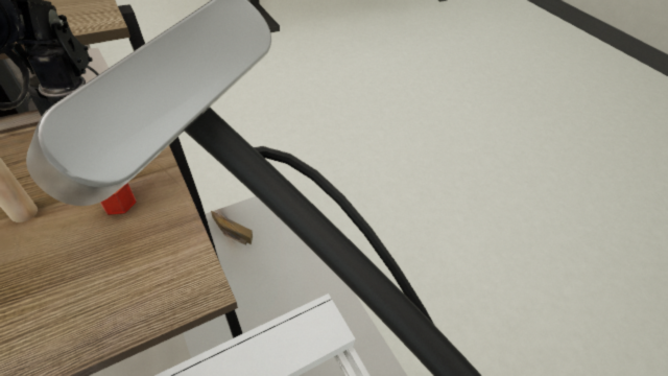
Is pixel (175, 168) farther from the camera than pixel (22, 365)? Yes or no? Yes
Going by depth from the camera, is pixel (74, 258) the nearer one relative to pixel (74, 62)? Yes or no? No
How far is pixel (43, 326) from me, looking through this camera (inches)? Roughly is fine. 16 in
So how far away from us is pixel (111, 344) in this picture (inches)? Roughly is fine. 16 in
